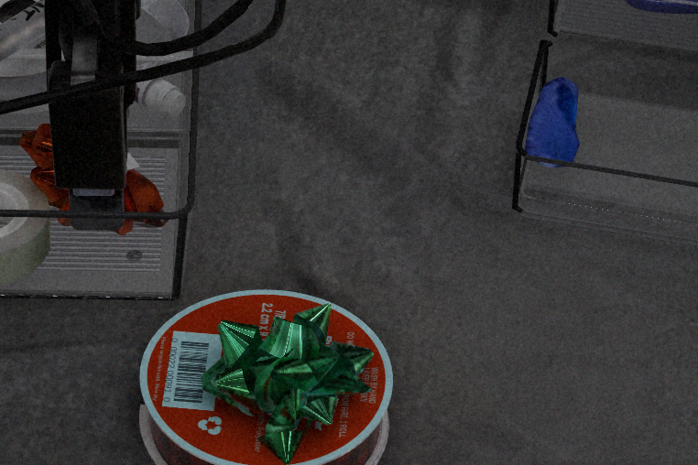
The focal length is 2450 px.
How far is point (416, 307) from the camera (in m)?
1.029
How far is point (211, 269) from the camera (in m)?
1.044
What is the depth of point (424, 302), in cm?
103.1
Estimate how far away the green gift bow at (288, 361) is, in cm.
96.4
